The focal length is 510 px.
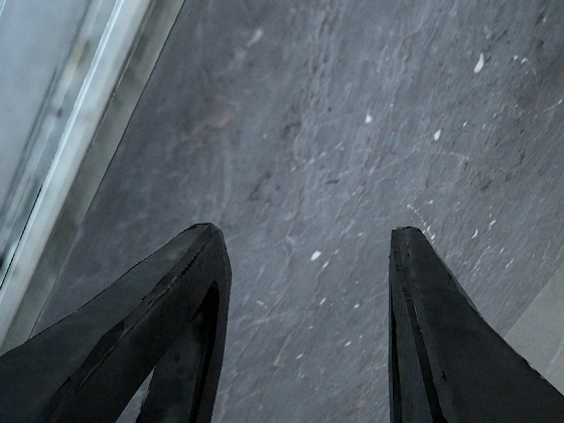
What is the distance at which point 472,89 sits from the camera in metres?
0.319

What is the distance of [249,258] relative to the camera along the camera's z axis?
11.68 inches

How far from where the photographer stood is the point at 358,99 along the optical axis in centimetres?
26.7

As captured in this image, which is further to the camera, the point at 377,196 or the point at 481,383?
the point at 377,196

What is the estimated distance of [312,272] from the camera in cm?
34.2

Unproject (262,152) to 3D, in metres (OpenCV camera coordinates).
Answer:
(-0.009, -0.029, 0.254)

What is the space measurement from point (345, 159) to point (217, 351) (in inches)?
8.52

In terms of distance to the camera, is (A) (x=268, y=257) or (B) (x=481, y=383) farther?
(A) (x=268, y=257)

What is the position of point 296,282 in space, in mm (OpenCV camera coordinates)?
(11, 47, 338)

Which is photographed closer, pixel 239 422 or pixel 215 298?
pixel 215 298

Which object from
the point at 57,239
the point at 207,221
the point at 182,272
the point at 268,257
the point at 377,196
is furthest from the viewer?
the point at 377,196

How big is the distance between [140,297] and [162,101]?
0.157m

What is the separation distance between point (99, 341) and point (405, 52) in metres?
0.246

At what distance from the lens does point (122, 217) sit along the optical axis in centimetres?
23.3

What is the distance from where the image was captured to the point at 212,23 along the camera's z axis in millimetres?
201

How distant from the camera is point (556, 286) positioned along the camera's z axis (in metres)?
0.747

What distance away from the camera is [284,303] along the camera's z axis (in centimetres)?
34.5

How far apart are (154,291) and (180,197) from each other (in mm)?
180

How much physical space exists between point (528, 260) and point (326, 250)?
387 millimetres

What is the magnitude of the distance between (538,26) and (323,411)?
0.390 metres

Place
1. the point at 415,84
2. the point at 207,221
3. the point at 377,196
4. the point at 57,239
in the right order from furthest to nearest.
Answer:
the point at 377,196
the point at 415,84
the point at 207,221
the point at 57,239

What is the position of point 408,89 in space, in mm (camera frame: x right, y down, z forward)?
(73, -70, 284)

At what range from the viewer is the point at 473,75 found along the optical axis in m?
0.310
